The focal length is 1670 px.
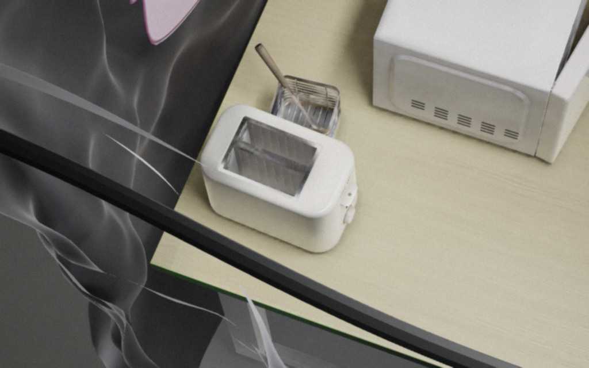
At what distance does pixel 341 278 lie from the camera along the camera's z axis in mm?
2543

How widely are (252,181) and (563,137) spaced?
0.485m

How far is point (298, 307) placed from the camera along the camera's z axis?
99.58 inches

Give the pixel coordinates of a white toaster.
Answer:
(286, 176)

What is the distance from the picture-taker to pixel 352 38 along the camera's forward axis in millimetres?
2695

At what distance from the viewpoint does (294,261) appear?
100.66 inches

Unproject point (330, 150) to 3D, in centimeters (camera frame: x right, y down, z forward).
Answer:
(5.3, -4.9, 244.3)

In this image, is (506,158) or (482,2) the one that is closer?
(482,2)

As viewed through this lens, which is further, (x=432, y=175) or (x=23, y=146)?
(x=432, y=175)

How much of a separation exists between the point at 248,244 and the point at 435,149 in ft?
1.083

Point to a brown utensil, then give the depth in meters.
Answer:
(285, 84), 2.555 meters

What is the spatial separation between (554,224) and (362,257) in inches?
11.75

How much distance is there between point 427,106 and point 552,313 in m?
0.365

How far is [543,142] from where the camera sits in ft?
8.278

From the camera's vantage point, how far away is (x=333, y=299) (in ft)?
3.949

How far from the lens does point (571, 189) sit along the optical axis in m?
2.576

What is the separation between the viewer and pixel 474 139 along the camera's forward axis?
103.01 inches

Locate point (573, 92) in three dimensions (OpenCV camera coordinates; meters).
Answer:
(0.397, -0.129, 2.365)

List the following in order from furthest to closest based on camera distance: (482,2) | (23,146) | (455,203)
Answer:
(455,203) → (482,2) → (23,146)
